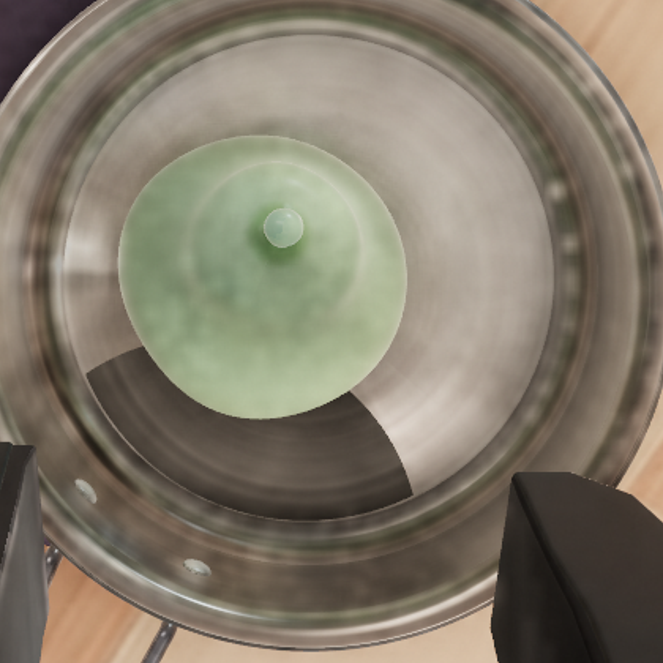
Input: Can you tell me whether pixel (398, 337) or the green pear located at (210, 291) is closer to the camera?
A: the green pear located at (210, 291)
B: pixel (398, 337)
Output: A: the green pear located at (210, 291)
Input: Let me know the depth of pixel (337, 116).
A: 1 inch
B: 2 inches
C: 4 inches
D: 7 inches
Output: D: 7 inches
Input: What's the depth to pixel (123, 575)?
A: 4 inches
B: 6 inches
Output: B: 6 inches
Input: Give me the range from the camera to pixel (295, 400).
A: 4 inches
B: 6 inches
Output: B: 6 inches
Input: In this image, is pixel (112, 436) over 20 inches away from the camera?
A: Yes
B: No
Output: B: No
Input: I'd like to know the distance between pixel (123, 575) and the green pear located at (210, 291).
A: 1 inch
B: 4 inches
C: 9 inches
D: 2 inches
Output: D: 2 inches
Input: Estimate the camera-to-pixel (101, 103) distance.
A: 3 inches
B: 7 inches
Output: B: 7 inches
